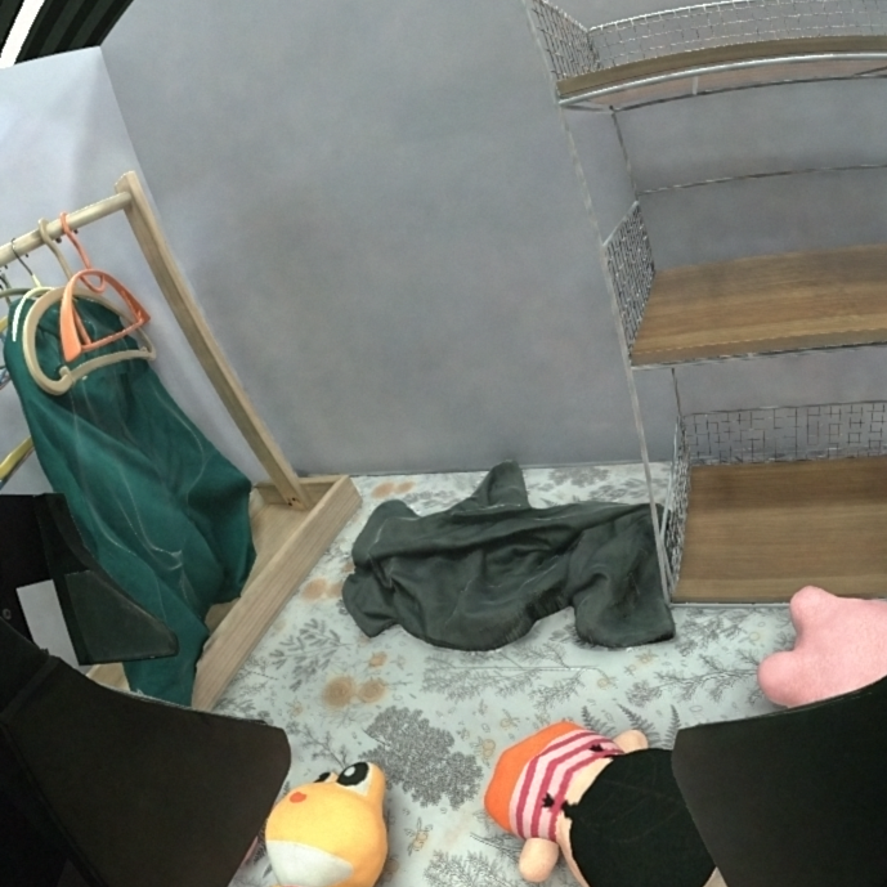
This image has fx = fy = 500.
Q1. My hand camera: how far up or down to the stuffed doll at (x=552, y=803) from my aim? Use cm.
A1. down by 17.8

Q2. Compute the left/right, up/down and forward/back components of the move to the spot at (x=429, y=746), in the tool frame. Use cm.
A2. left by 5.3, down by 23.9, forward by 25.2

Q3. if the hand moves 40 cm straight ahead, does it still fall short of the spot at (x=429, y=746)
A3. No

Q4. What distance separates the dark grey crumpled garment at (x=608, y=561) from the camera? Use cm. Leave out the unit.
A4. 45.3

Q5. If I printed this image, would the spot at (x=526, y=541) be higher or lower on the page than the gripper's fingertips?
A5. Higher

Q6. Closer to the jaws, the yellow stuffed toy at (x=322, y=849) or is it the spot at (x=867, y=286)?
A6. yellow stuffed toy at (x=322, y=849)

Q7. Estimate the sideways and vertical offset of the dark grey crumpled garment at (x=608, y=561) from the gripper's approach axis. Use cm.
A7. right by 11.0, down by 10.1

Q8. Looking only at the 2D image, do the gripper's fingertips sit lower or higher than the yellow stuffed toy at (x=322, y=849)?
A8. Higher

